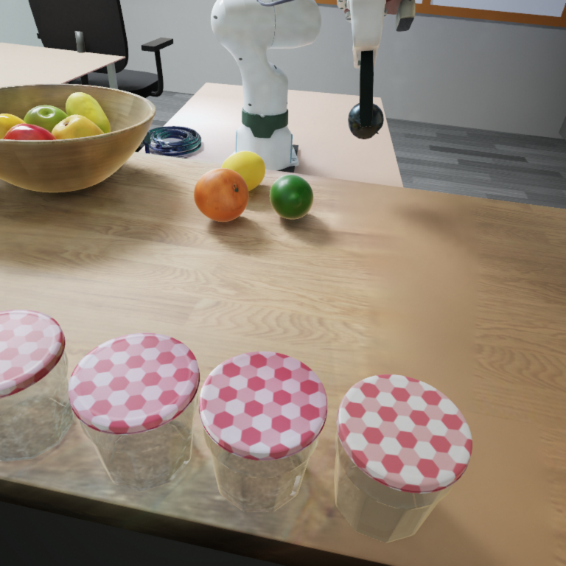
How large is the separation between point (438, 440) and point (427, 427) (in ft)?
0.036

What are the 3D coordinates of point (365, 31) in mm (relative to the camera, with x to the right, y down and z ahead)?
(113, -344, 634)

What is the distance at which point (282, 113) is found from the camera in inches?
45.13

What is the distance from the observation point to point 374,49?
670mm

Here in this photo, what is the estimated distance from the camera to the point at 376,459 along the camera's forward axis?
287 millimetres

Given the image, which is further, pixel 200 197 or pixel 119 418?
pixel 200 197

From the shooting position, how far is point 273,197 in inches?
26.87

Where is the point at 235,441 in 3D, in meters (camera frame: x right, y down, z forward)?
(-0.030, 0.099, 0.290)

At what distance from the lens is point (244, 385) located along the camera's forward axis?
0.327m

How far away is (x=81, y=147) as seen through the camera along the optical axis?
62.7 centimetres

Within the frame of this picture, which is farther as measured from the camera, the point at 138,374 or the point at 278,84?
the point at 278,84

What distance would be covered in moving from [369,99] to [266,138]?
49.0cm

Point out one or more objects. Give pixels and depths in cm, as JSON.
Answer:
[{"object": "green lemon", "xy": [298, 201], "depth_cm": 66.4}, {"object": "orange fruit", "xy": [217, 193], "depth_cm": 64.1}, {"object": "dark plum", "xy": [370, 131], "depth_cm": 74.2}]

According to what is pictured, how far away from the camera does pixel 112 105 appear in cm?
83.6

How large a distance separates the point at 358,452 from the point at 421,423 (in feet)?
0.171

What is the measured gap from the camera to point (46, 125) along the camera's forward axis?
74.9 cm

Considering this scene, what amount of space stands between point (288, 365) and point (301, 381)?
0.68 inches

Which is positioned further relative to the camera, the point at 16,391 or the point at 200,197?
the point at 200,197
